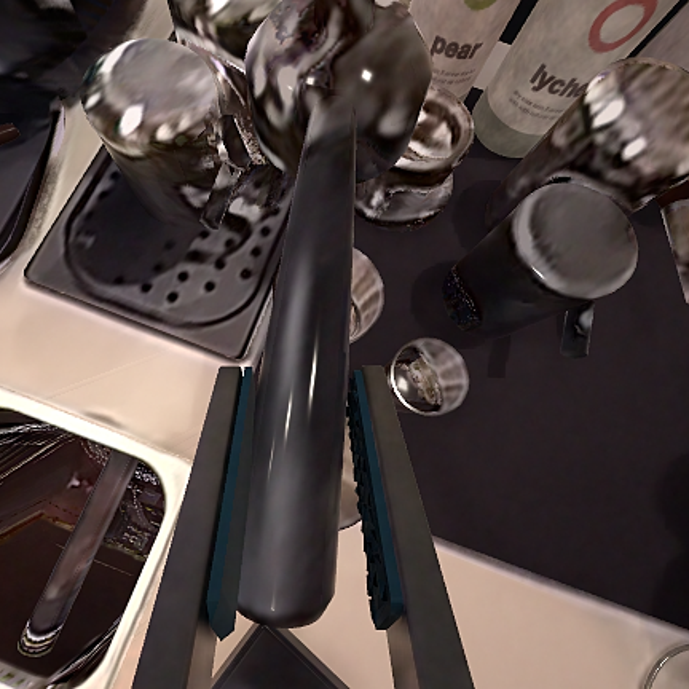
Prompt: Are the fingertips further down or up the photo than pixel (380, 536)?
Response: up

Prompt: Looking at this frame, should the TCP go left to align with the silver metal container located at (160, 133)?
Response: yes

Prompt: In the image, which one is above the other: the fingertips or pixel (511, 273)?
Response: pixel (511, 273)

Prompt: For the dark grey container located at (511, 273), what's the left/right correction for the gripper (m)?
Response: 0.115 right

